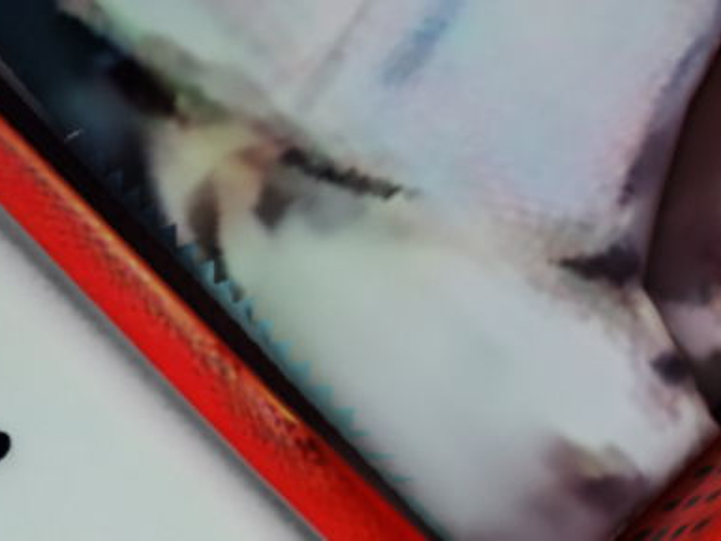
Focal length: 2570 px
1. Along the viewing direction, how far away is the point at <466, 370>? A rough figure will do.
81 cm
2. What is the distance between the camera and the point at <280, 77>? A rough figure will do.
86 cm
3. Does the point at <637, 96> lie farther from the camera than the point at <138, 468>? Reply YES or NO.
YES
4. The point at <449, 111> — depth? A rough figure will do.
85 cm
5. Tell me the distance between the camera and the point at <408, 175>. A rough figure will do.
84 cm
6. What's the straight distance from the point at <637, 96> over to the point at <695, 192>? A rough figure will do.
4 cm
